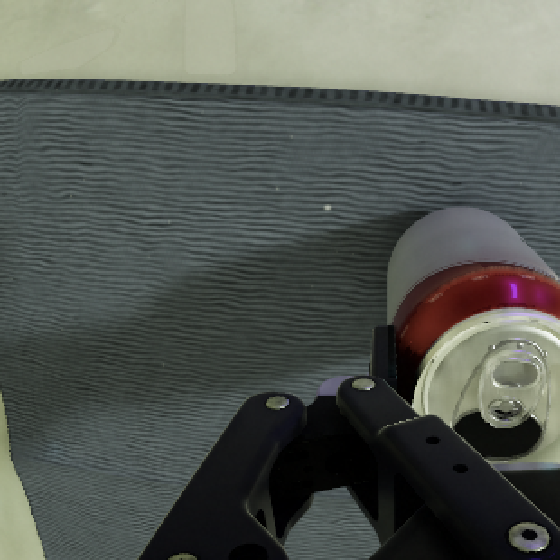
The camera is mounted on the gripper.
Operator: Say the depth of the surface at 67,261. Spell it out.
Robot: eleven inches
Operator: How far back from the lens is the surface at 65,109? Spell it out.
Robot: ten inches
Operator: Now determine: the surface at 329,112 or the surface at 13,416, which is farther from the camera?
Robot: the surface at 13,416
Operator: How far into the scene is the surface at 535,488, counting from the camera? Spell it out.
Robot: three inches
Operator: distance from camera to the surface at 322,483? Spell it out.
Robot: five inches
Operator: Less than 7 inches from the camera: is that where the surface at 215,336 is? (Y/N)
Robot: N
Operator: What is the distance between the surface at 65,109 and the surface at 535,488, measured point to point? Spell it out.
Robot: ten inches
